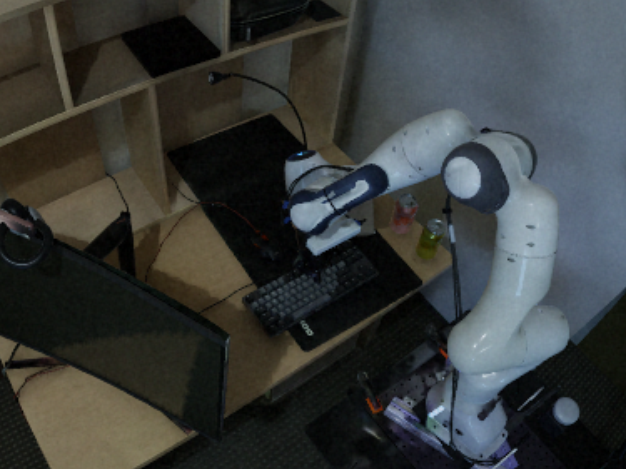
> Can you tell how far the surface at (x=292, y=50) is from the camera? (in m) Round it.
1.7 m
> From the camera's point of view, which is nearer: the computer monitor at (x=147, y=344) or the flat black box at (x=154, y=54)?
The computer monitor
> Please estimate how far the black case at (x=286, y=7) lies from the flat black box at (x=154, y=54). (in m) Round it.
0.3 m
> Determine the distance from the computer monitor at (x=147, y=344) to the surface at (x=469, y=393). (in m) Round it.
0.6 m
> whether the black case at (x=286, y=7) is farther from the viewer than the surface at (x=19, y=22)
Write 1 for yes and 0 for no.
1
